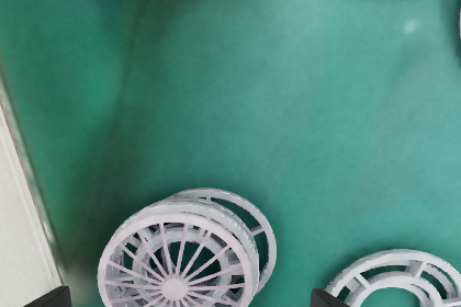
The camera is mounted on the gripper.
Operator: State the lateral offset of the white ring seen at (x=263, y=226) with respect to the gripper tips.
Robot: right by 2.6 cm
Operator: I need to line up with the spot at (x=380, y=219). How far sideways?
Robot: right by 6.9 cm
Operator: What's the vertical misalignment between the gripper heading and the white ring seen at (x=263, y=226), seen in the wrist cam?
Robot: up by 1.3 cm
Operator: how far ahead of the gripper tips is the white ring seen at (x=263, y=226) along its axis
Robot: around 2.6 cm
